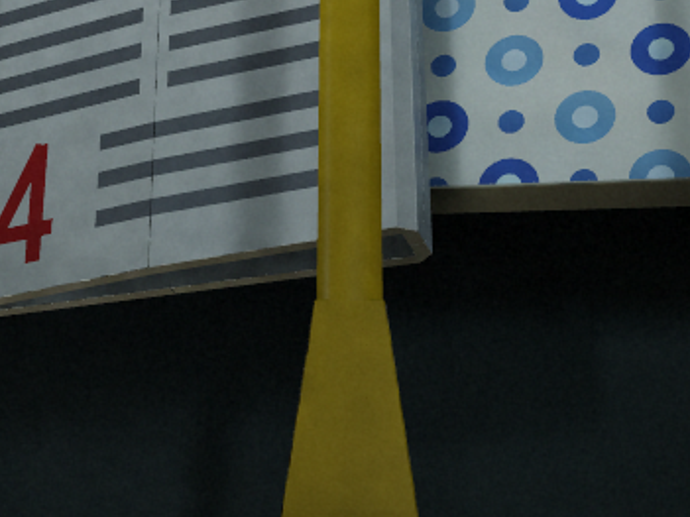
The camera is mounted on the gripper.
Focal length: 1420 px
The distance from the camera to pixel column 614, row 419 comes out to 24.0 centimetres.
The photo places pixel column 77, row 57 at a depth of 24.3 centimetres.
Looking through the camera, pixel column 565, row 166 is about 22.0 centimetres away.
